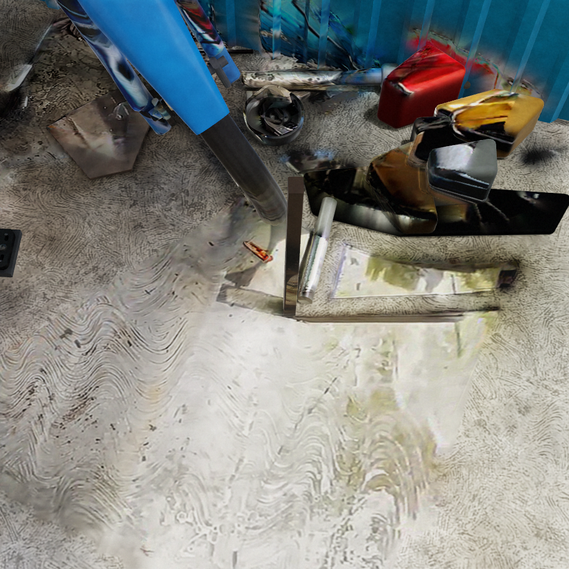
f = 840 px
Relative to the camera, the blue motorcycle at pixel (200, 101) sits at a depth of 1.06 m.
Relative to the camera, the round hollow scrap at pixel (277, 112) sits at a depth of 1.62 m.
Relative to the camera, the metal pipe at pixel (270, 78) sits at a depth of 1.66 m.
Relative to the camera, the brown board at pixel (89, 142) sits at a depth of 1.61 m.
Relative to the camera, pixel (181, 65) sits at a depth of 1.04 m.
